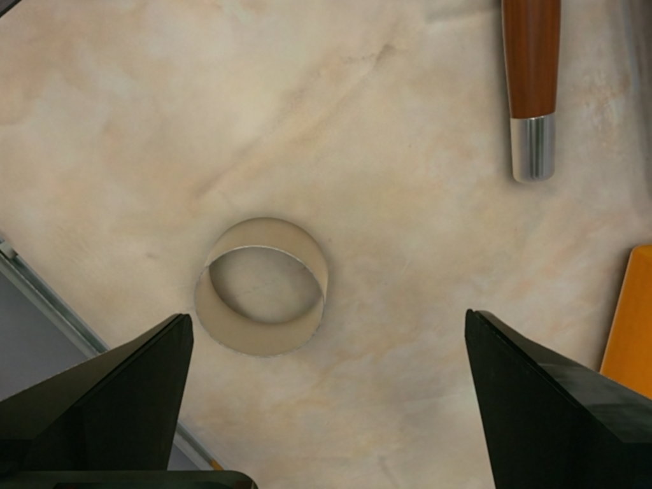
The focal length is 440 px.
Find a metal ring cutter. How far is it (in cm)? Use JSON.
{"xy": [224, 332], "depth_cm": 24.2}
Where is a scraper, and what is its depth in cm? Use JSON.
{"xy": [528, 72], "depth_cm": 19.2}
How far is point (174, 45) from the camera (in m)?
0.20
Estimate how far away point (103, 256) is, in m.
0.25
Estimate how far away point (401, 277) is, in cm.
25.5
